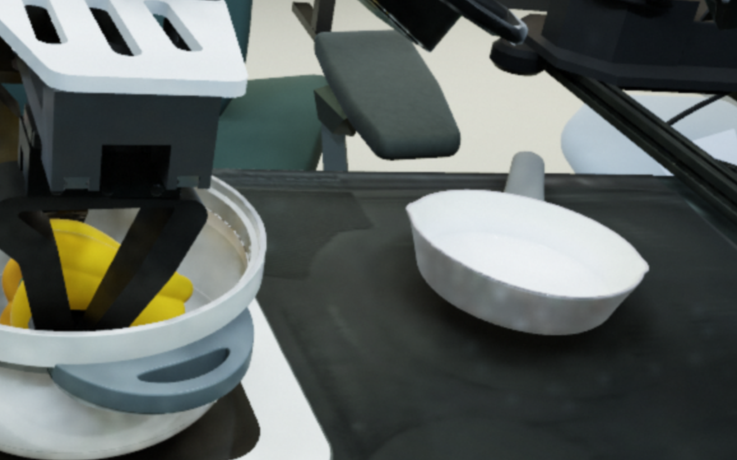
> Please determine whether point (324, 40) is closer to the camera than the white frying pan at (534, 279). (Y/N)
N
> Point (427, 36) and point (495, 57): how much farther off is the second one? No need to be exact.
Estimated 53 cm.
> Depth check: is point (713, 208) in front of point (315, 259) from the camera's point of view? (Y/N)
N
> Depth of point (375, 182) from the viewer? No need to be exact.
55 cm from the camera.
> What's the distance between point (713, 208) and the white frying pan at (534, 279)? No need to be exact.
I get 20 cm.
